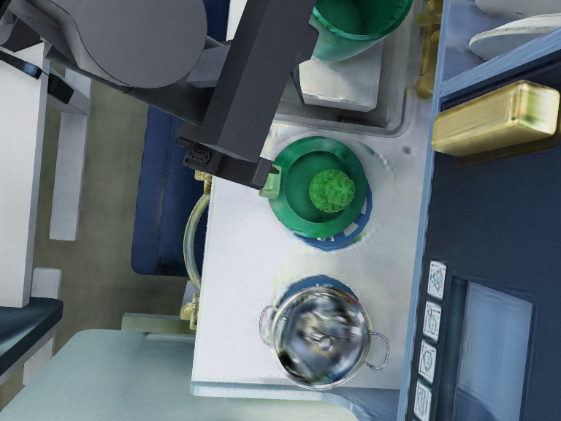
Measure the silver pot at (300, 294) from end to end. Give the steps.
Actual size ≈ 10.2 cm
Endpoints: (274, 362), (368, 315)
Size in pixels = √((368 - 274)² + (362 - 315)²) = 105 px
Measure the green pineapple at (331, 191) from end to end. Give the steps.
Actual size ≈ 4.2 cm
Endpoints: (317, 174), (345, 207)
Size in pixels = √((345 - 317)² + (207 - 174)²) = 43 px
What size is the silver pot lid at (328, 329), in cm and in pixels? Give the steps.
Actual size ≈ 9.1 cm
Endpoints: (287, 371), (354, 304)
Size in pixels = √((354 - 287)² + (371 - 304)²) = 95 px
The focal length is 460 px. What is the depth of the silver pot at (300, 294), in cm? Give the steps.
Depth = focal length · actual size / size in pixels = 460 · 10.2 / 105 = 44.7 cm
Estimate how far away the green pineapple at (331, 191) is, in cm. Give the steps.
Depth = focal length · actual size / size in pixels = 460 · 4.2 / 43 = 44.9 cm
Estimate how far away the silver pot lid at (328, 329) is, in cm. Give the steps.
Depth = focal length · actual size / size in pixels = 460 · 9.1 / 95 = 44.1 cm
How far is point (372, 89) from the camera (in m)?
0.486
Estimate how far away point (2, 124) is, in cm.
56.9
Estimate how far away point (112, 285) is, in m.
1.318
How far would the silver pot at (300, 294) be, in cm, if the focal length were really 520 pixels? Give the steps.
Depth = focal length · actual size / size in pixels = 520 · 10.2 / 105 = 50.5 cm
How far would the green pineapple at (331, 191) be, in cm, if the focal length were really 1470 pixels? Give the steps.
Depth = focal length · actual size / size in pixels = 1470 · 4.2 / 43 = 143.6 cm
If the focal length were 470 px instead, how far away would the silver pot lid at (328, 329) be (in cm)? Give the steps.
Depth = focal length · actual size / size in pixels = 470 · 9.1 / 95 = 45.0 cm
